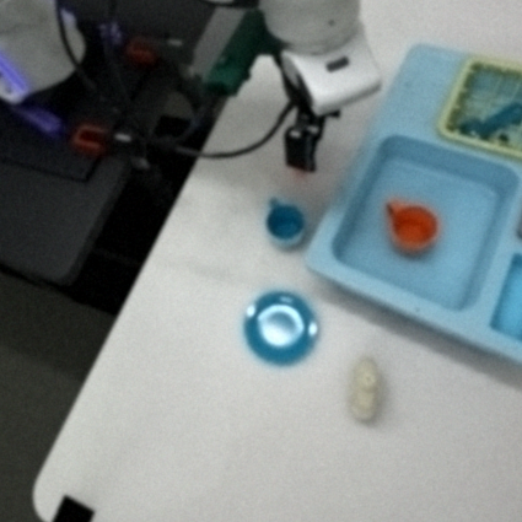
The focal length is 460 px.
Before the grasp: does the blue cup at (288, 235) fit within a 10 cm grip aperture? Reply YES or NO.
YES
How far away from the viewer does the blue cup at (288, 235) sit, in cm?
68.9 cm
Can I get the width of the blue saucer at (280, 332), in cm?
9.7 cm
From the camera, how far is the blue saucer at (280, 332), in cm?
62.7 cm
